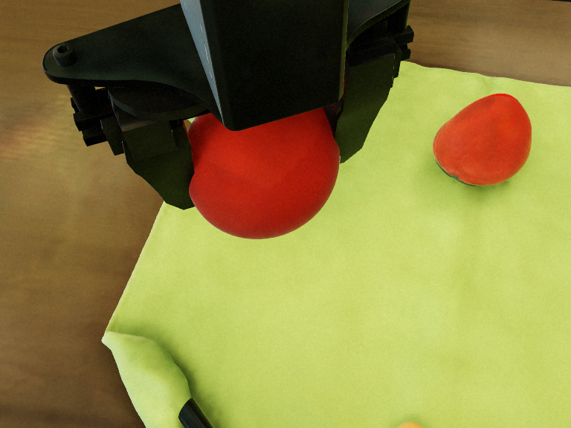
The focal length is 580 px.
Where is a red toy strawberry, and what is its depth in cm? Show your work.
Pixel: (474, 143)
Opposite edges: (446, 173), (527, 113)
Size in pixels = √((527 − 446)² + (173 − 113)²) = 101 px
Physical size ≈ 4.4 cm
Depth = focal length × physical size / size in pixels = 580 × 4.4 / 101 = 25.3 cm
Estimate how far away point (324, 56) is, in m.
0.120
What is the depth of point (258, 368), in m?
0.238
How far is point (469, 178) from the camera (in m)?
0.268
